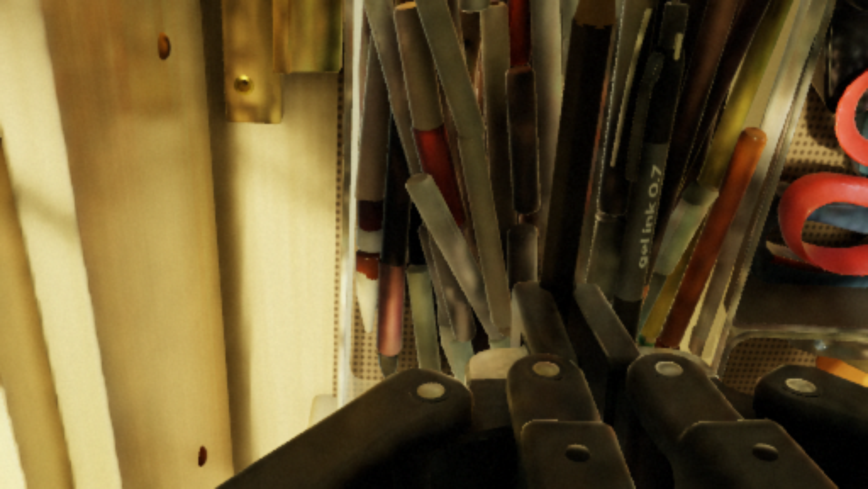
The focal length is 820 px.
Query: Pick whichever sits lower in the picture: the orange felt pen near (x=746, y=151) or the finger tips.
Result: the finger tips
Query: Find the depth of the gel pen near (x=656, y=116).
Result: 0.27 m
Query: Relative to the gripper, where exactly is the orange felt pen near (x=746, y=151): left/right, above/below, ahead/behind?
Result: right: 0.08 m, up: 0.01 m and forward: 0.10 m
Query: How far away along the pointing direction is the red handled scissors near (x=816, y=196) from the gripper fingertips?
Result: 0.11 m
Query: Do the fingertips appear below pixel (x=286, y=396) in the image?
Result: no
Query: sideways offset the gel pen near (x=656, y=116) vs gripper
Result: right: 0.05 m
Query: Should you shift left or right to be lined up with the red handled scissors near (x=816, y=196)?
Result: right
